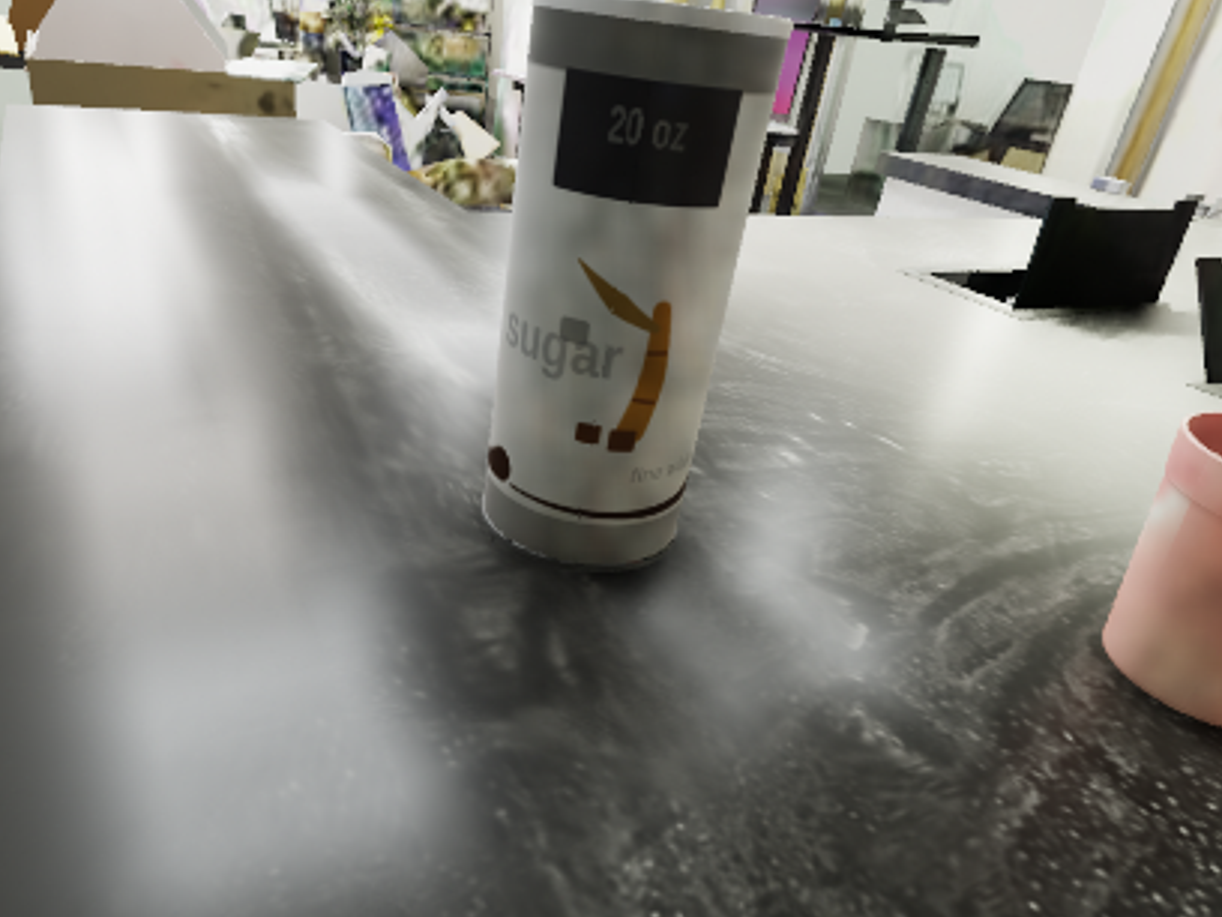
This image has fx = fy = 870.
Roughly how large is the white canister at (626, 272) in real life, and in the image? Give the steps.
Real size: about 17.3 cm
Endpoints: (587, 571), (660, 21)
Size in pixels = sqrt((660 - 587)^2 + (571 - 21)^2) = 555 px
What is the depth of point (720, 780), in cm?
23.5
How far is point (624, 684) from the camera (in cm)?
26.4
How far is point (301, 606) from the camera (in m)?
0.28
